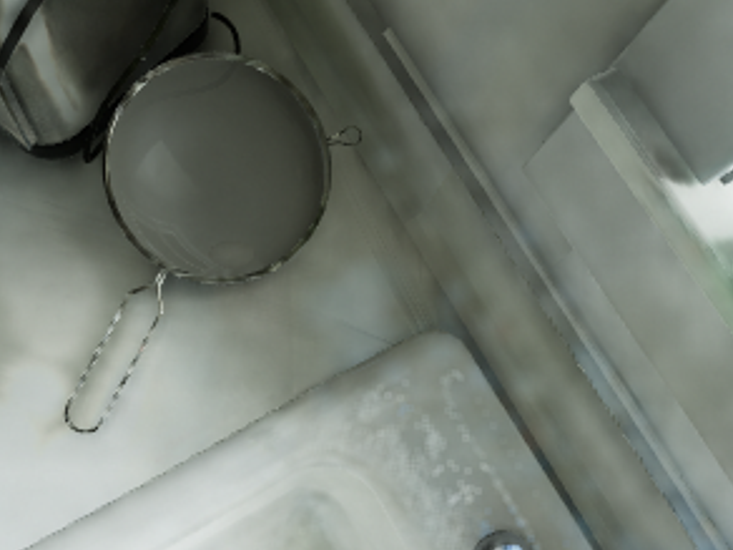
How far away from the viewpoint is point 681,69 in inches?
13.38

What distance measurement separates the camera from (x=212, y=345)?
0.52 metres

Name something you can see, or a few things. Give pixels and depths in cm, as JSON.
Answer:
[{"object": "wire sieve", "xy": [269, 159], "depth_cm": 57.6}]

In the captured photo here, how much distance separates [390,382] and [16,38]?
0.39 meters

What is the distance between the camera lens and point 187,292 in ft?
1.75

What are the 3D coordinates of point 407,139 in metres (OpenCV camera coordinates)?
(0.031, -0.117, 0.578)

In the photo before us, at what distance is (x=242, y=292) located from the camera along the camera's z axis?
54.6 cm

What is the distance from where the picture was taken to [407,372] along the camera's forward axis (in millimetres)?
535

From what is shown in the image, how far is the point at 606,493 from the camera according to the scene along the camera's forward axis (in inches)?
20.85

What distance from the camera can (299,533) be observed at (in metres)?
0.64

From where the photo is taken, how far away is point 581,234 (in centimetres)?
42.7

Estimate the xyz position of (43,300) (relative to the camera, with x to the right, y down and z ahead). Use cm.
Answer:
(-29.4, 2.4, 50.1)

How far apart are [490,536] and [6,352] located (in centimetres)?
45.5

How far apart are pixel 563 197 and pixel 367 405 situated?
0.746ft
